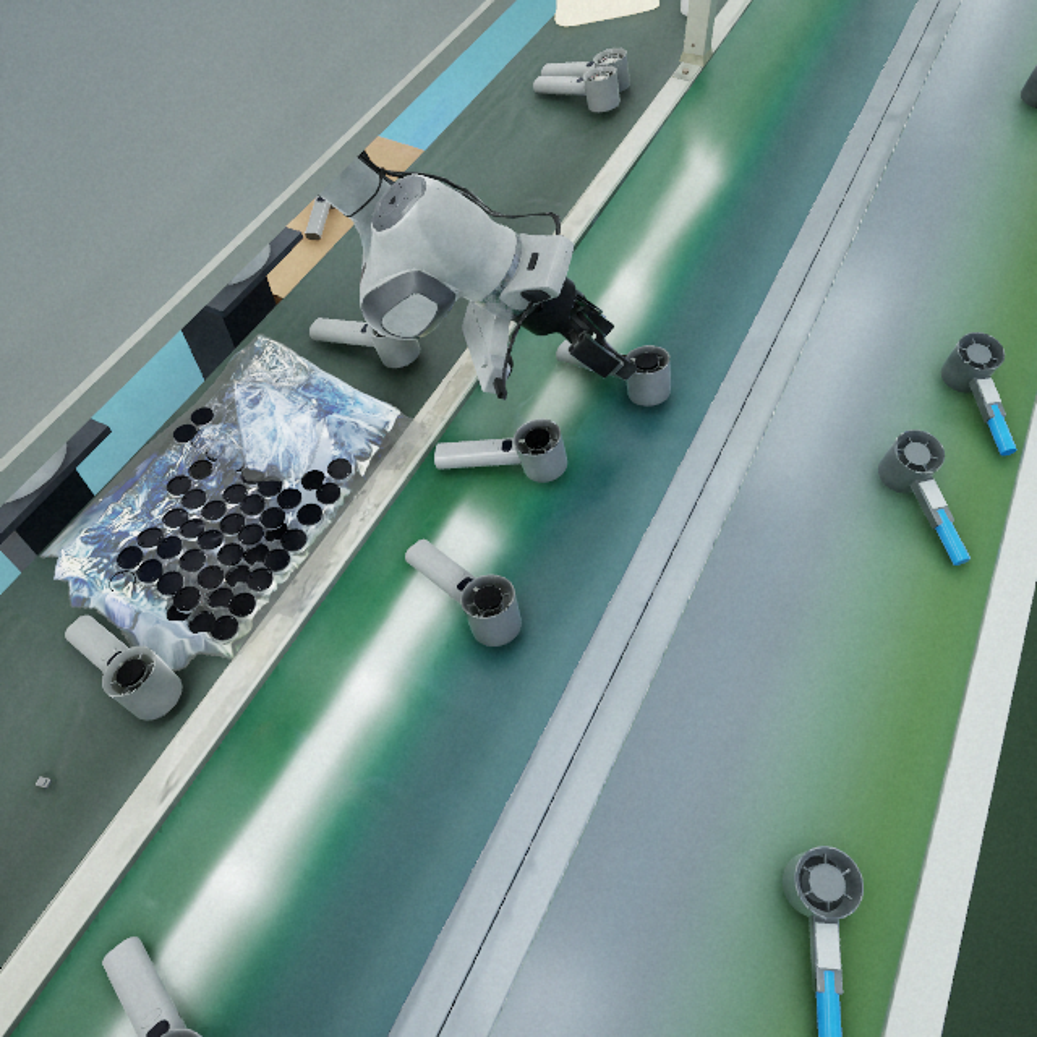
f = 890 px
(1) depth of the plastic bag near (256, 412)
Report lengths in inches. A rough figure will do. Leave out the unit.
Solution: 42
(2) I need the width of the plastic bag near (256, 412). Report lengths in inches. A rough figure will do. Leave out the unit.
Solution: 16
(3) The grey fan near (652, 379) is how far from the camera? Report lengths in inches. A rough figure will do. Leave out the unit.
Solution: 43
